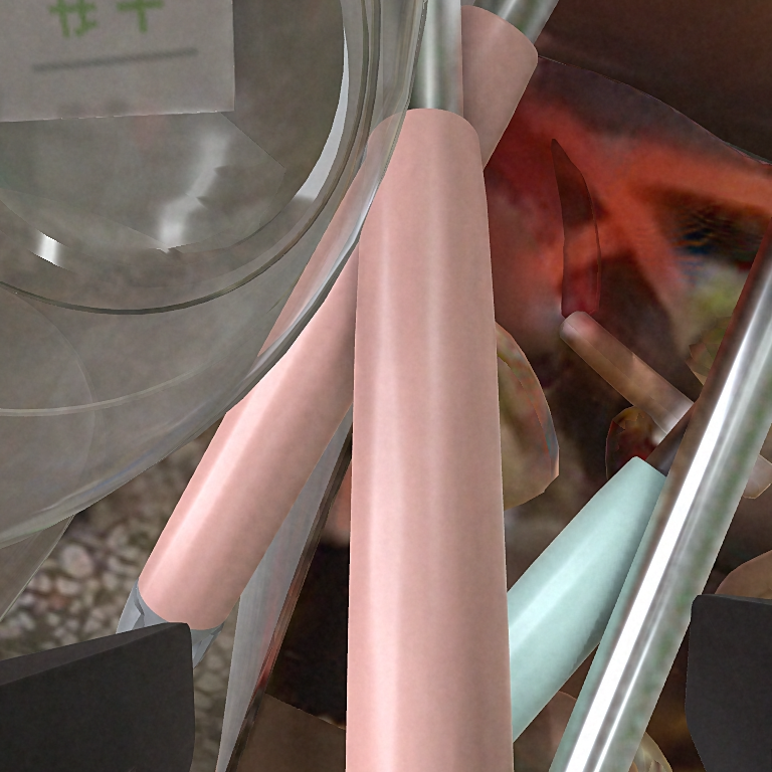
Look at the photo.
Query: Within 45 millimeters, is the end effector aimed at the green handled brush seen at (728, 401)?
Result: No
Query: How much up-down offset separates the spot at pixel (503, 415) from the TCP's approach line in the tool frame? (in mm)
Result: up by 3
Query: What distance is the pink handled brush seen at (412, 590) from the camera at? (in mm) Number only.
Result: 95
